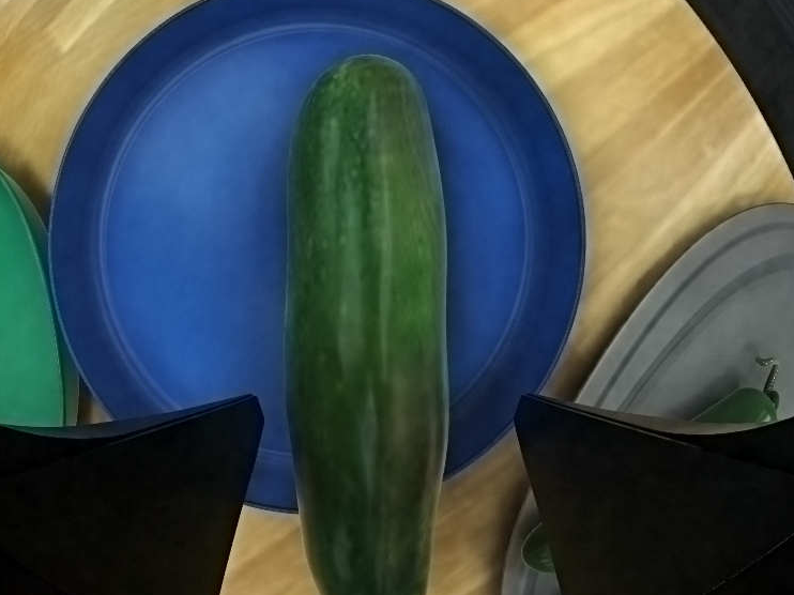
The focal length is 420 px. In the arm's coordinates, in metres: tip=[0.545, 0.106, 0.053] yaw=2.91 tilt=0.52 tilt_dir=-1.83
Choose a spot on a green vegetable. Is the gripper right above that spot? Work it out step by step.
Green vegetable: pixel (339, 164)
Spot straight below the gripper: (387, 387)
Gap right in the image ~ -0.012 m
Gap up in the image ~ 0.064 m
Image right, in the arm's axes = (cos(yaw), sin(yaw)) = (cos(2.91), sin(2.91)) = (-0.973, 0.230)
Image up, in the arm's axes = (-sin(yaw), cos(yaw)) = (-0.230, -0.973)
Move = gap right * image right + gap up * image up = -0.012 * (-0.973, 0.230) + 0.064 * (-0.230, -0.973) = (-0.003, -0.065) m
Target = tip + move = (0.545, 0.106) + (-0.003, -0.065) = (0.542, 0.041) m
Distance to move = sqrt((-0.003)**2 + (-0.065)**2) = 0.065 m
Lined up (within 0.02 m)? 0.065 >= 0.02, so no
